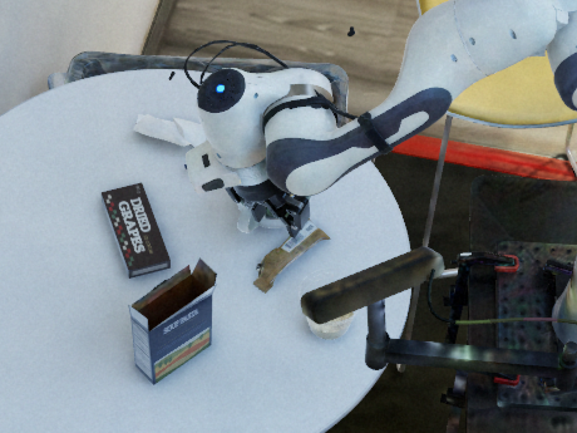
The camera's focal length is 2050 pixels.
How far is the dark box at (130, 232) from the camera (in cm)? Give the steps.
Physical size ~ 6.8 cm
Opposite edges: (114, 238), (156, 223)
Size in pixels = sqrt((156 - 114)**2 + (238 - 223)**2) = 45 px
Depth = focal length * physical size / size in pixels = 2050 * 6.8 / 45 = 309.8 cm
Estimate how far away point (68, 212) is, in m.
3.12
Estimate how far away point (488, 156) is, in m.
4.53
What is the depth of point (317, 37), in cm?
478.2
